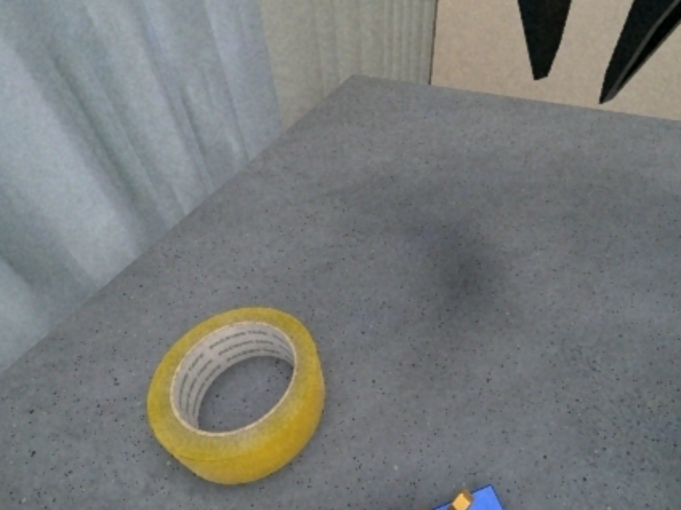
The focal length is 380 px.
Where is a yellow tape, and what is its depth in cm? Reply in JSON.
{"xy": [209, 457], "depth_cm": 21.2}
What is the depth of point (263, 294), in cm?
35.5
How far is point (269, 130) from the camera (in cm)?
59.7
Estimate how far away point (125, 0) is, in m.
0.35
